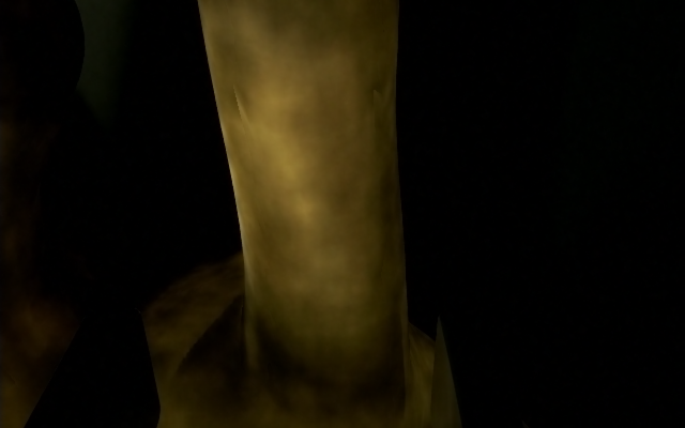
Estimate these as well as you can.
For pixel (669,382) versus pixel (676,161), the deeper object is pixel (669,382).
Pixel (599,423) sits 0.156 m from the camera.
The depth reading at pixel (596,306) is 0.154 m.
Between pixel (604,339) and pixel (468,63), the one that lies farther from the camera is pixel (604,339).
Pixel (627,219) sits 0.142 m from the camera.
